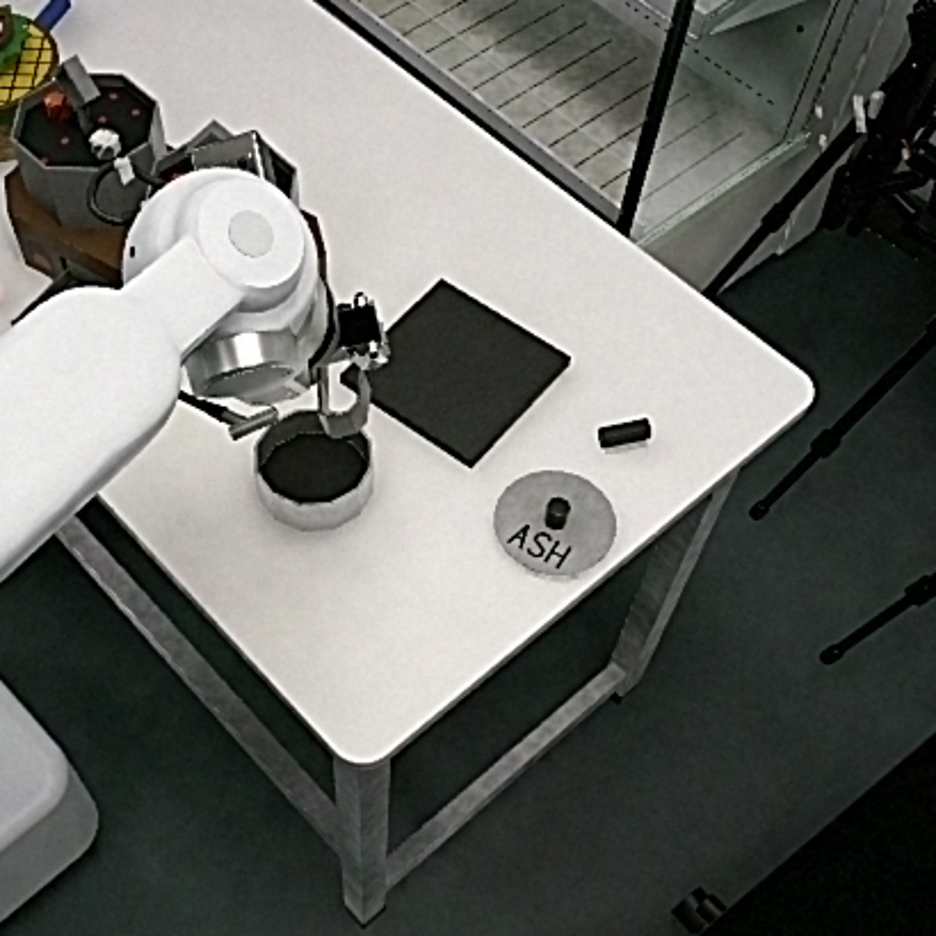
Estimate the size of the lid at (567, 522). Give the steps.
True span ≈ 11.0 cm
Opposite edges: (493, 522), (615, 522)
Span in the image = 615 − 493 = 122 px
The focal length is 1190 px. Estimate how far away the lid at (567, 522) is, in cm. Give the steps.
Distance from the camera = focal length × true span / span in the image = 1190 × 11.0 / 122 = 107.3 cm
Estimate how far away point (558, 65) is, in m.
2.015
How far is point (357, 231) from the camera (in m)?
1.253
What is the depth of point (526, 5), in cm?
208.8
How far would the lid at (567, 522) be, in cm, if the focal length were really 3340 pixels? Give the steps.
Distance from the camera = focal length × true span / span in the image = 3340 × 11.0 / 122 = 301.1 cm
